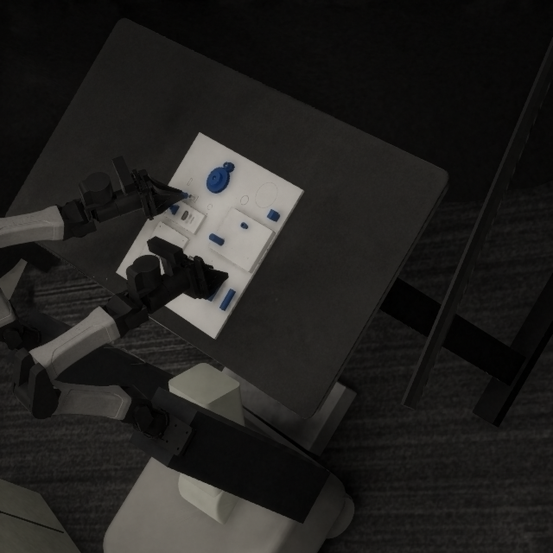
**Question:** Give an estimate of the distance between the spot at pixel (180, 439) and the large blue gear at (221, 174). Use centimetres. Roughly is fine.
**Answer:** 63 cm.

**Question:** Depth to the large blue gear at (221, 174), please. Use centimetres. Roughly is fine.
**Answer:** 431 cm.

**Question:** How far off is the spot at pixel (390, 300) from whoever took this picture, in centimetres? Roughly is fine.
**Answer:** 412 cm.

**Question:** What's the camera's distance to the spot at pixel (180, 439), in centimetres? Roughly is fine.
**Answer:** 411 cm.

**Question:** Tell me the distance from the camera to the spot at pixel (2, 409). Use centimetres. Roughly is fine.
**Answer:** 562 cm.

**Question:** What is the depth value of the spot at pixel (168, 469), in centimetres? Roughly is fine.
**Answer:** 483 cm.

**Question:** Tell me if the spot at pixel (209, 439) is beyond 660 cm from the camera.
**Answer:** No.

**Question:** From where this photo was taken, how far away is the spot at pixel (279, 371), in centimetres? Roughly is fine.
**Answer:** 403 cm.

